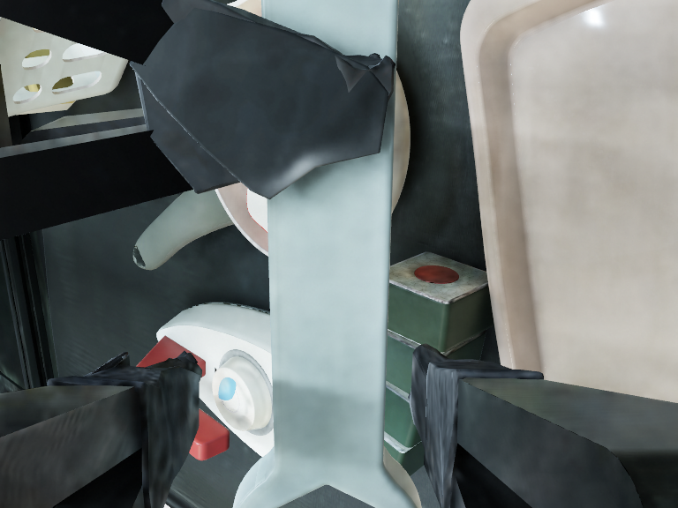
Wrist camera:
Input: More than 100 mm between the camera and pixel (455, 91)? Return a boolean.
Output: true
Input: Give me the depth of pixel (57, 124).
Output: 13 cm
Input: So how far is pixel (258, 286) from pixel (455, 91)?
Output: 17 cm
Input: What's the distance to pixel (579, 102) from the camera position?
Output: 23 cm
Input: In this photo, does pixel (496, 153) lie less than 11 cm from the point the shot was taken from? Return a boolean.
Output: false
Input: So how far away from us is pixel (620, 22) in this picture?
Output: 22 cm
